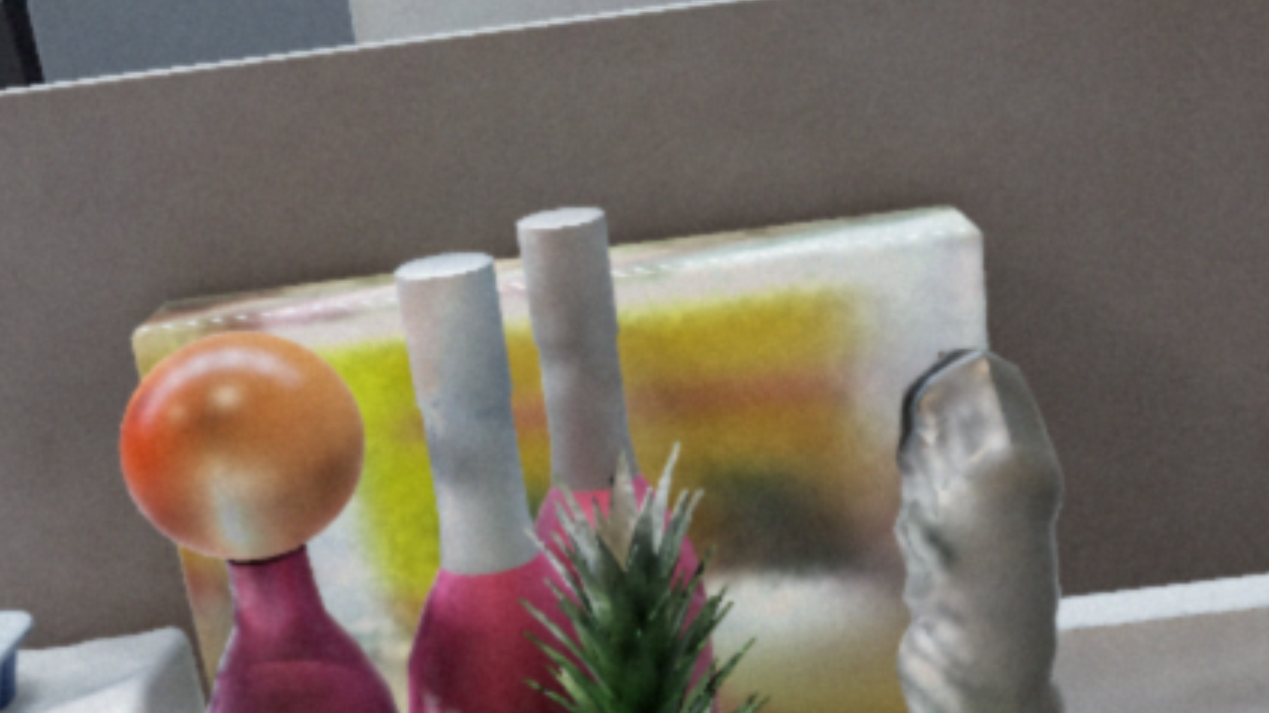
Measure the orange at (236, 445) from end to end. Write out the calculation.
Actual size ≈ 8.3 cm
Edge pixels: (121, 445), (366, 445)
Size in the image = 366 − 121 = 245 px
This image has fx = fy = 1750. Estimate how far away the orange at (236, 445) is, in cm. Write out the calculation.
Depth = focal length × actual size ÷ size in the image = 1750 × 8.3 ÷ 245 = 59.3 cm
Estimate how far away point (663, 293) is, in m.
0.782
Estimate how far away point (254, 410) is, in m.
0.584
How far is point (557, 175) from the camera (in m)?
0.838
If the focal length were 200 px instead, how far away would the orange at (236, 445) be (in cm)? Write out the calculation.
Depth = focal length × actual size ÷ size in the image = 200 × 8.3 ÷ 245 = 6.8 cm
